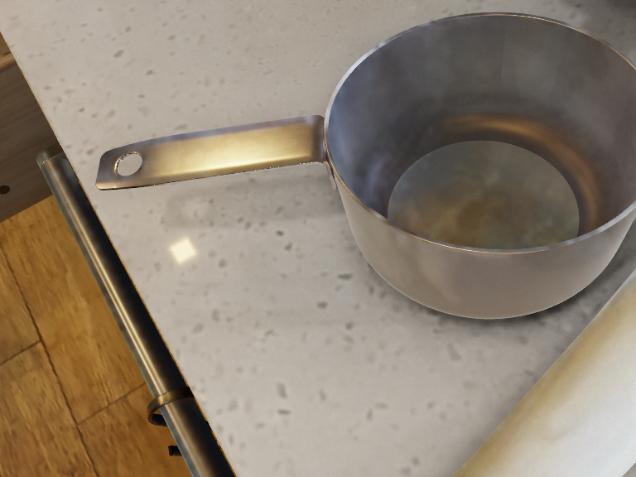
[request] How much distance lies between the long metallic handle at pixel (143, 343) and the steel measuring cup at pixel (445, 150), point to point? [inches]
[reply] 5.9
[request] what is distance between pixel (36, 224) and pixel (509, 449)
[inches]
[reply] 56.1
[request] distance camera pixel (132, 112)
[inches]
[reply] 10.9
